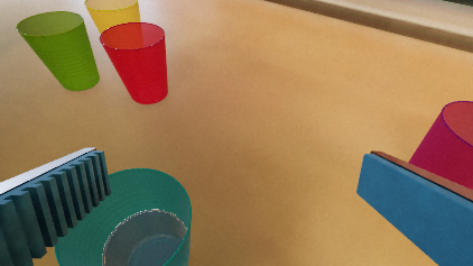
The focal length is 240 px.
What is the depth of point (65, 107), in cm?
32.5
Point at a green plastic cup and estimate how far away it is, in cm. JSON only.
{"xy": [75, 62], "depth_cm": 31.2}
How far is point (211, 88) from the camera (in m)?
0.365
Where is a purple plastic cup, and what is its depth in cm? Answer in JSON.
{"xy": [461, 127], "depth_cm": 24.0}
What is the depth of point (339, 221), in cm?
23.3
